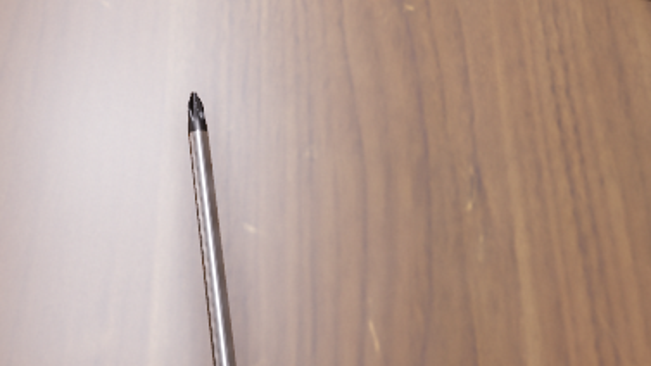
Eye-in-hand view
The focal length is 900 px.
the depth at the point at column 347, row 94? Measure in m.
0.288 meters.
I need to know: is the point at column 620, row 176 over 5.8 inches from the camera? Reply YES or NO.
YES.
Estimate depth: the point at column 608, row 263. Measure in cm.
28.1 centimeters.
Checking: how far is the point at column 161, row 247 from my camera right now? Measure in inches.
10.3 inches.
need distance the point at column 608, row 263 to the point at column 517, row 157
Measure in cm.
4.0 centimeters.
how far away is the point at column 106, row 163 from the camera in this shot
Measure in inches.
10.6 inches.
